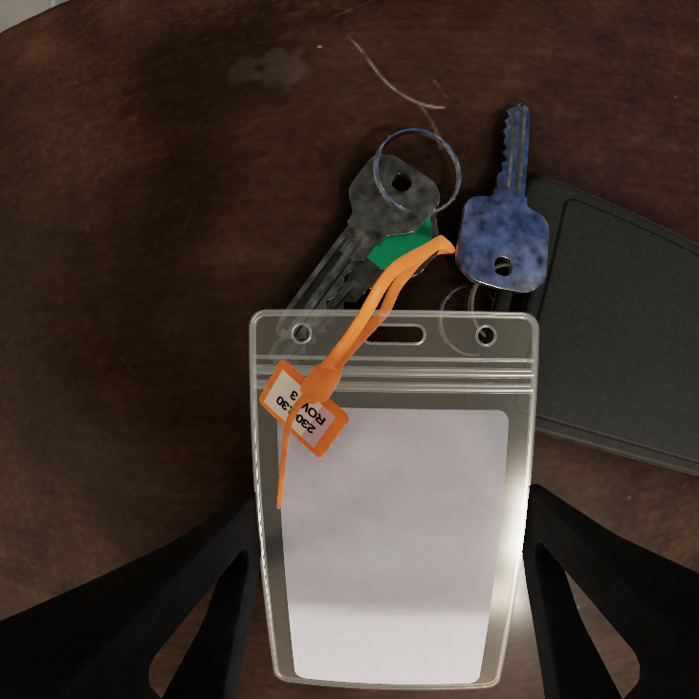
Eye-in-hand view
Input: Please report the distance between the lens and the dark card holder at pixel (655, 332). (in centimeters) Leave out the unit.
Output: 10.3
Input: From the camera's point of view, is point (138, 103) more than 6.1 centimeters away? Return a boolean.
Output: True
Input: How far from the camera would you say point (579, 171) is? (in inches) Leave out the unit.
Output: 4.4
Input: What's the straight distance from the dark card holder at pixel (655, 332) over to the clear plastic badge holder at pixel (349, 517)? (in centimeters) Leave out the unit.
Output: 9.3
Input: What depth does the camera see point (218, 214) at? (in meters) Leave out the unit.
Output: 0.119
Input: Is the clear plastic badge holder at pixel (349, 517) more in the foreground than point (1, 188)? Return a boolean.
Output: True
